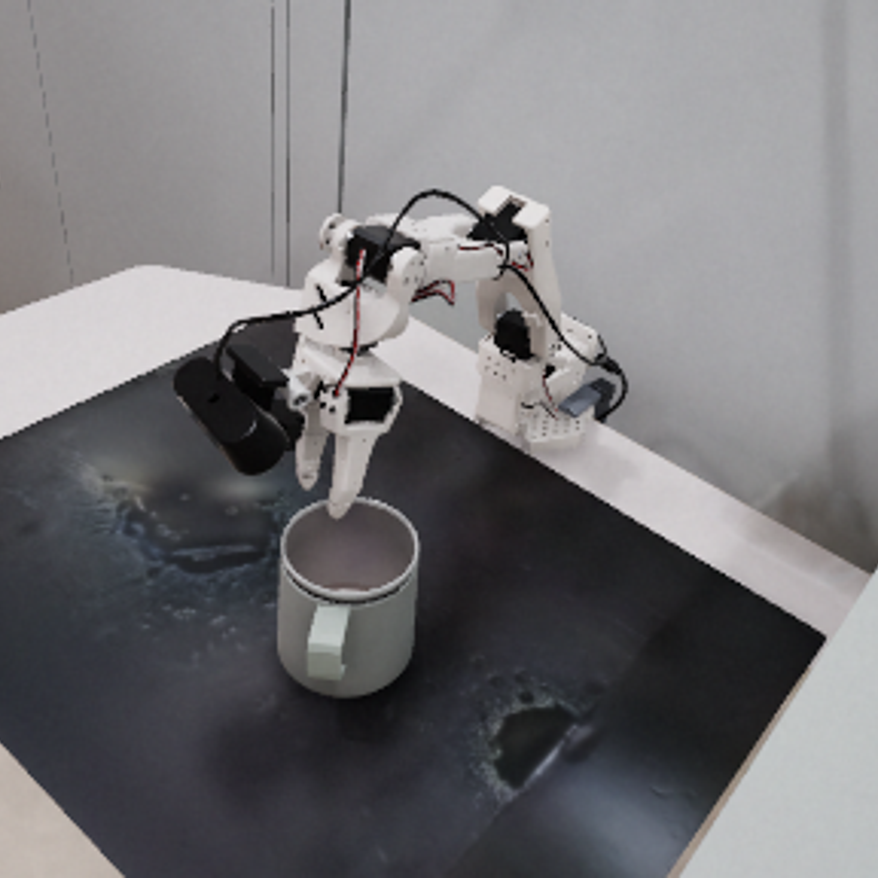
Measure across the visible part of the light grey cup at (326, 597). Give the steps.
Actual size: about 8.6 cm
Edge pixels: (277, 597), (414, 597)
Apparent size = 414 - 277 = 137 px
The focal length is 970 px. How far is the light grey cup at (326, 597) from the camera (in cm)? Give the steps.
Distance from the camera = focal length * actual size / apparent size = 970 * 8.6 / 137 = 60.9 cm
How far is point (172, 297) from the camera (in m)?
0.972
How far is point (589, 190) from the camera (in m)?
0.909
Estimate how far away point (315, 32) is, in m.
1.040
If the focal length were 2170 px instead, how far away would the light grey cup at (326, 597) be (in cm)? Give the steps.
Distance from the camera = focal length * actual size / apparent size = 2170 * 8.6 / 137 = 136.2 cm
